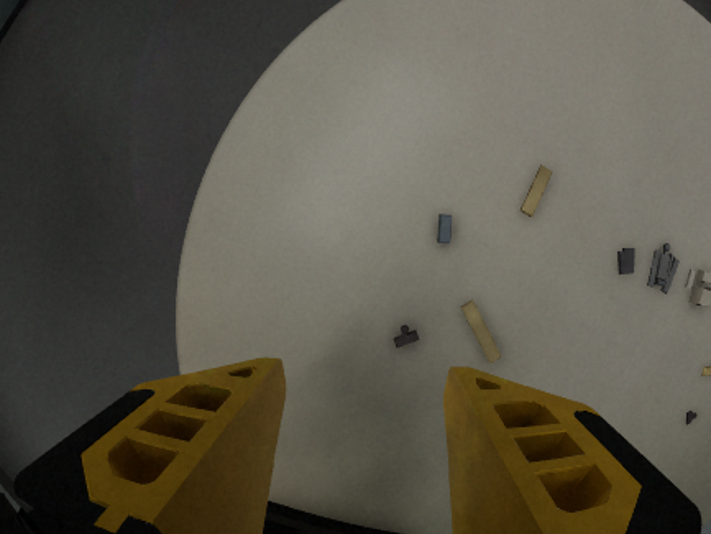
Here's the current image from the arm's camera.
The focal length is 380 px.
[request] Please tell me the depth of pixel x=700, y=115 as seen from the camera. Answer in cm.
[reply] 24.3 cm
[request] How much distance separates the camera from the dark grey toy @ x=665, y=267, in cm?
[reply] 25.6 cm
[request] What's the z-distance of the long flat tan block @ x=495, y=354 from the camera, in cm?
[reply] 27.1 cm
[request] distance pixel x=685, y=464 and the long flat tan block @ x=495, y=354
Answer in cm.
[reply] 32.4 cm
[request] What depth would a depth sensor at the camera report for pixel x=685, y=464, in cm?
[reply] 27.8 cm
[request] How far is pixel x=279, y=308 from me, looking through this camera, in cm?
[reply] 28.0 cm
